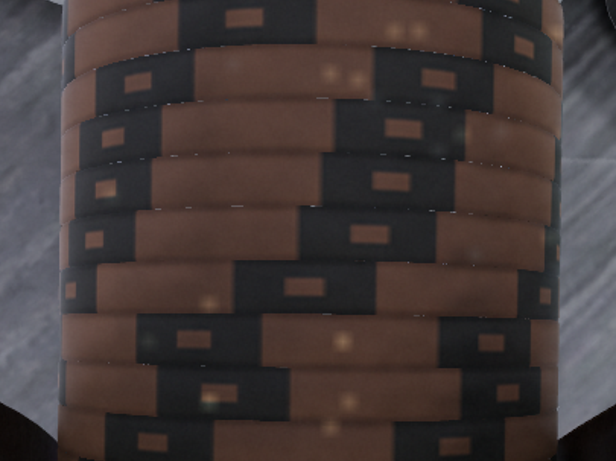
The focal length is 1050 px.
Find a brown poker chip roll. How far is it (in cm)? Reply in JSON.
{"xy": [231, 212], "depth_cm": 6.6}
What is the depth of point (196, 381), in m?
0.066
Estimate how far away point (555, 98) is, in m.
0.076
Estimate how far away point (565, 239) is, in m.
0.200
